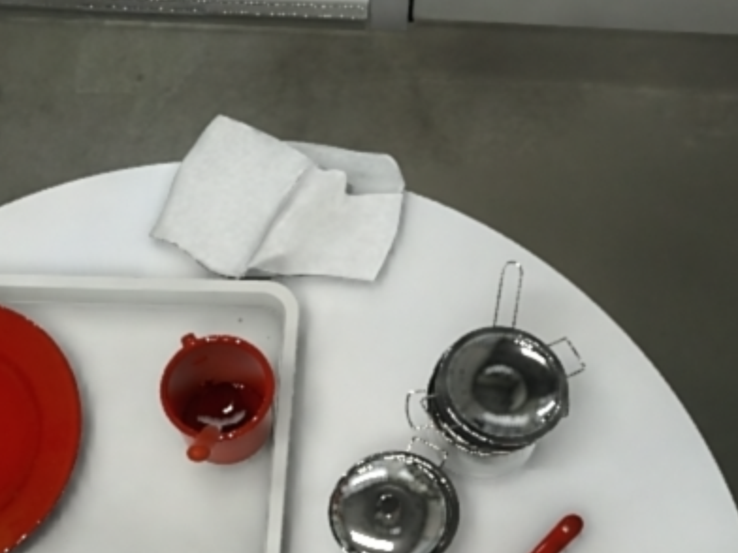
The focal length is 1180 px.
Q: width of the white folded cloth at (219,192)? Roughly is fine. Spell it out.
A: Twenty-one centimetres
